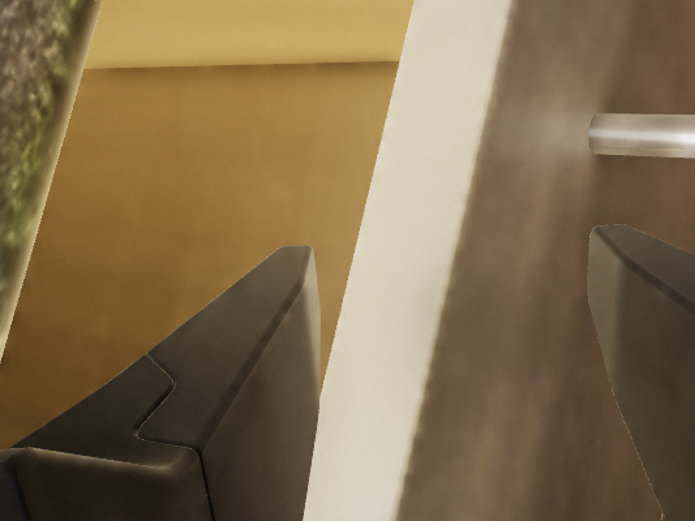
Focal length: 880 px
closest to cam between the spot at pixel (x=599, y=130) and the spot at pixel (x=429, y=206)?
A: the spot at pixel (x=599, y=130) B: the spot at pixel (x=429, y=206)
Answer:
B
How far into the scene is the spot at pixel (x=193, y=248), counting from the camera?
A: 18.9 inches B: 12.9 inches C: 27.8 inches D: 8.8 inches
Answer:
B
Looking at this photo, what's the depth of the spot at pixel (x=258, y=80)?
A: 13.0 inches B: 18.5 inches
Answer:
A
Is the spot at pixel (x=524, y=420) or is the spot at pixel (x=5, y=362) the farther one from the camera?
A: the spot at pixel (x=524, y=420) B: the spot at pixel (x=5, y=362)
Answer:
B
